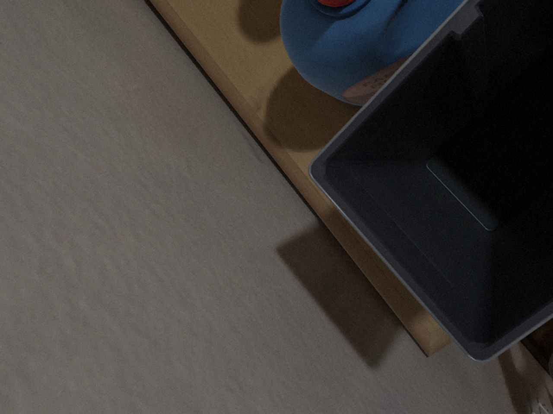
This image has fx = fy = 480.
Can you tell me whether the point at (432, 108) or the point at (144, 116) is closer to the camera?
The point at (432, 108)

What's the depth to the point at (229, 220)? Round it. Don't use digits.
Forty-nine centimetres

Find which of the point at (153, 36) and the point at (286, 31) lies farther from the camera.
The point at (153, 36)

I'd like the distance from the camera to the point at (379, 309). Round it. Don't use digits.
Sixty-three centimetres

In this picture, how far from the camera is the point at (298, 188)? Round it. Don't use digits.
Sixty-seven centimetres

